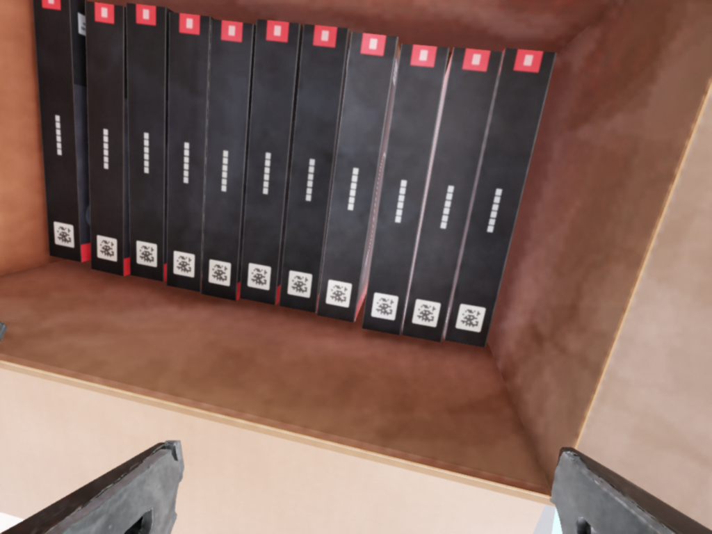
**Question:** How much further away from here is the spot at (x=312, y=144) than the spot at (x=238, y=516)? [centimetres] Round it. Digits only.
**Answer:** 6

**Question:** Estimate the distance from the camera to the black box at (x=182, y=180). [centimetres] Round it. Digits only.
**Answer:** 25

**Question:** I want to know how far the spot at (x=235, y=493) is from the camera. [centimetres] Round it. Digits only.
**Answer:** 17

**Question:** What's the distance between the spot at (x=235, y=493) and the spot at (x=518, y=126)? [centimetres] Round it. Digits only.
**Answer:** 24

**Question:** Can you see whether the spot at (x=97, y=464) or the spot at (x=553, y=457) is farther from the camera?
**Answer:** spot at (x=97, y=464)

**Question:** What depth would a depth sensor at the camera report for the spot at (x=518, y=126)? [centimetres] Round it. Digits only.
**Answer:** 21

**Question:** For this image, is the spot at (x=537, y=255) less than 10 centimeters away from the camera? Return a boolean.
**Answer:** False

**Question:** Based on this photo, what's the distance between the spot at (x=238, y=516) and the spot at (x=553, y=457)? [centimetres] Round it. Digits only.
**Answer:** 15

